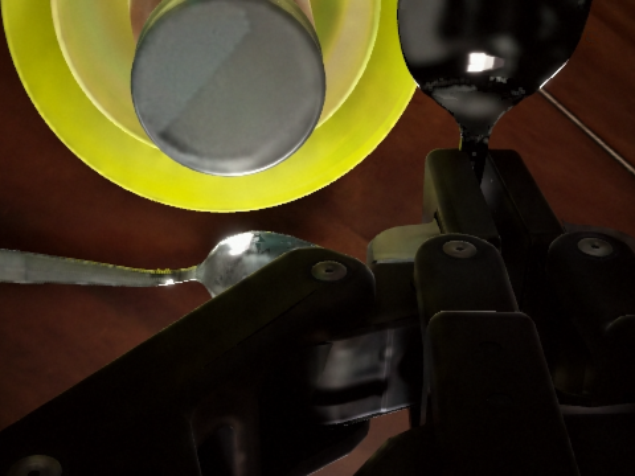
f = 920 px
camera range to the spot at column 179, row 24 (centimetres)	18.8
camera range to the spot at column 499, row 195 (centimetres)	15.2
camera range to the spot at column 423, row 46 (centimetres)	15.2
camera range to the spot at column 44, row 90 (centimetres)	26.2
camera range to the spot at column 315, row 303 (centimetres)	11.3
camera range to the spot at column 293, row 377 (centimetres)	12.1
